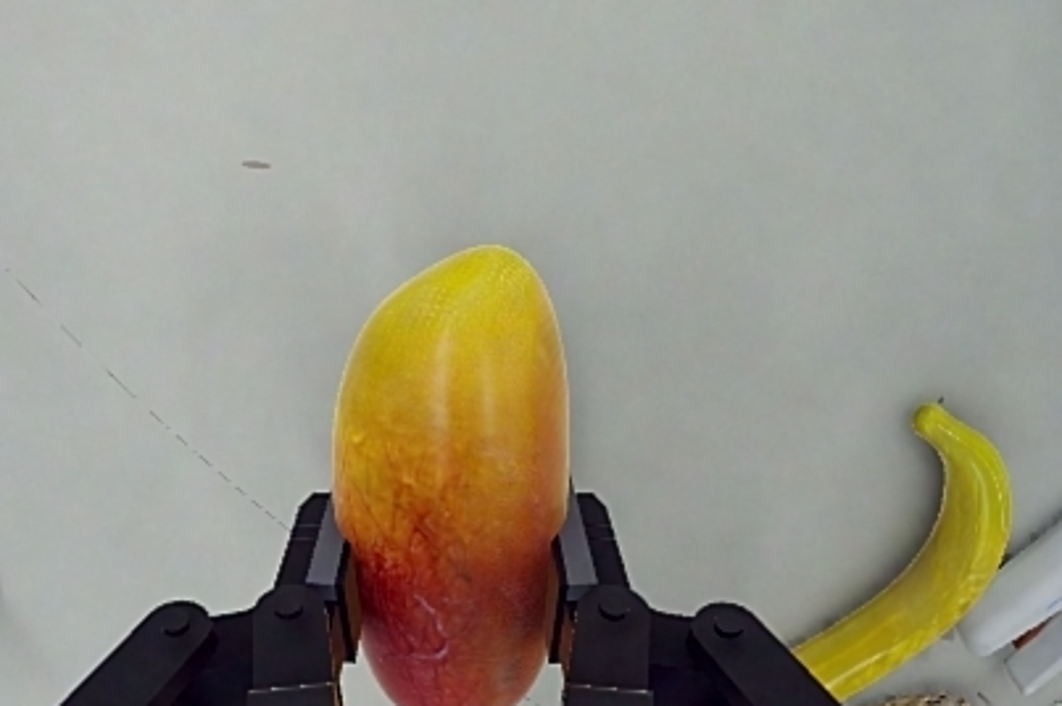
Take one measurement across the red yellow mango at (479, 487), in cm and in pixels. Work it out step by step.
Actual size: about 4.2 cm
Edge pixels: (332, 487), (568, 487)
Apparent size = 568 - 332 = 236 px
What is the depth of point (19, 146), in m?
0.165
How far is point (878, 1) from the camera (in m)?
0.149
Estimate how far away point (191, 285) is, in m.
0.182
